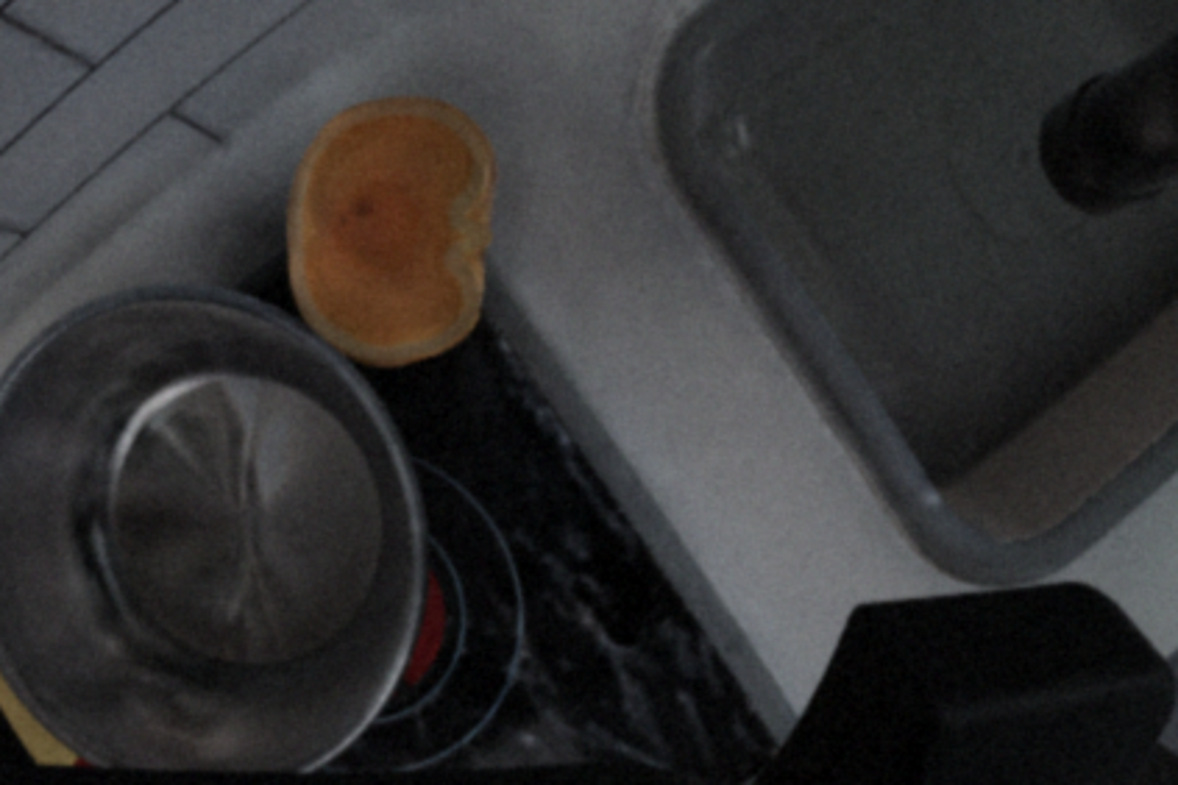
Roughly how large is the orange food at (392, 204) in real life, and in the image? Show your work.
Actual size ≈ 6.2 cm
Edges: (392, 97), (392, 367)
Apparent size = 367 - 97 = 270 px
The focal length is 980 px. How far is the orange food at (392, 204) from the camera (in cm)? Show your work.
Depth = focal length × actual size / apparent size = 980 × 6.2 / 270 = 22.5 cm
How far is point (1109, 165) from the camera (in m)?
0.140
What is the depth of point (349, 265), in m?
0.225
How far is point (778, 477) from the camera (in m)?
0.245
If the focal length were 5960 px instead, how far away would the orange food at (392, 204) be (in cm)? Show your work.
Depth = focal length × actual size / apparent size = 5960 × 6.2 / 270 = 136.9 cm
